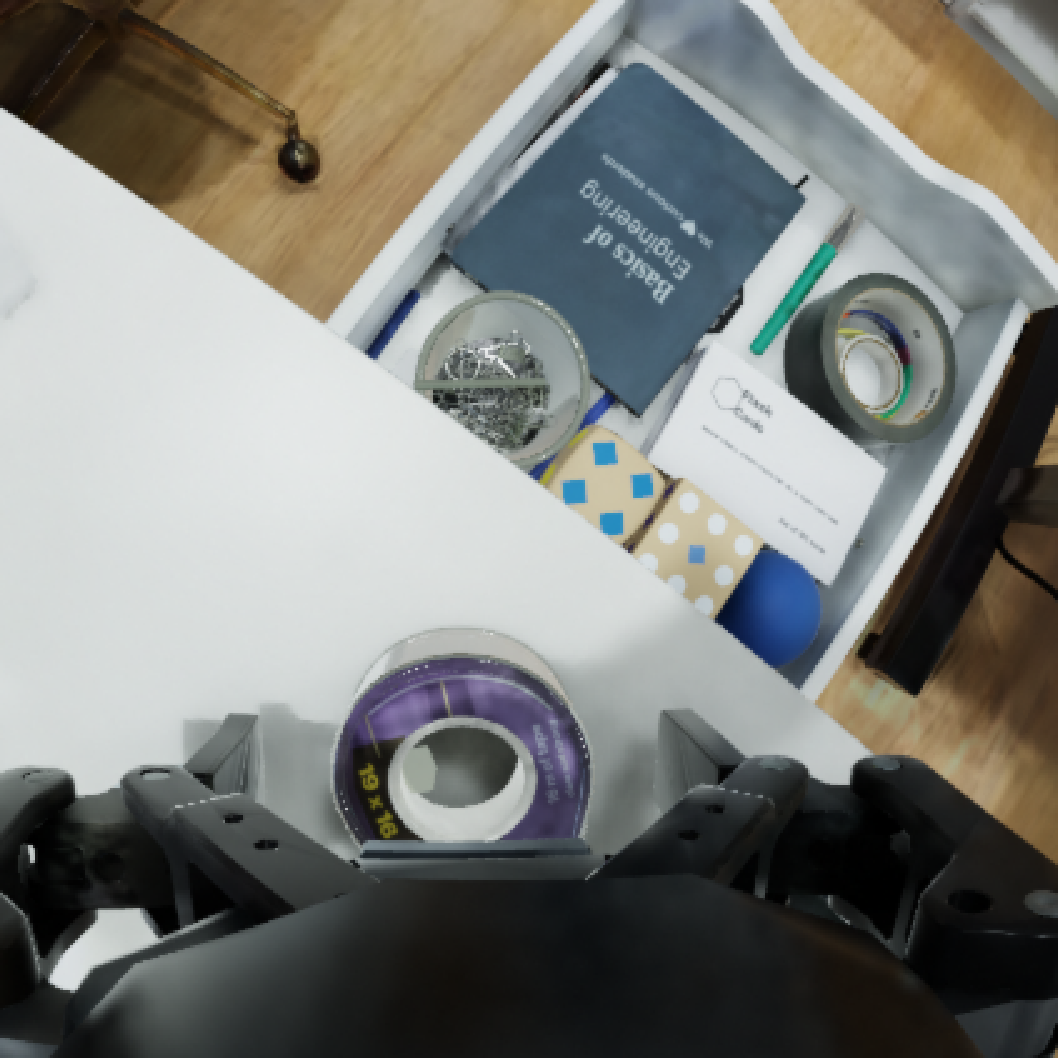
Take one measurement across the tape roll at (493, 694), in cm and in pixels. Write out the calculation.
True span ≈ 4.9 cm
Edge pixels: (335, 740), (584, 730)
Apparent span = sqrt((584 - 335)^2 + (740 - 730)^2) = 249 px
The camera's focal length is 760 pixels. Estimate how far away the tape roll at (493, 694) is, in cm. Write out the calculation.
Depth = focal length * true span / apparent span = 760 * 4.9 / 249 = 15.0 cm
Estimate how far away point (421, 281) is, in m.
0.408
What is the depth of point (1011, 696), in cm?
93.2
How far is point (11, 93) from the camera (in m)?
0.880
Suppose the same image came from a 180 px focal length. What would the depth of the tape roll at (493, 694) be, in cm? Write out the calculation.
Depth = focal length * true span / apparent span = 180 * 4.9 / 249 = 3.5 cm
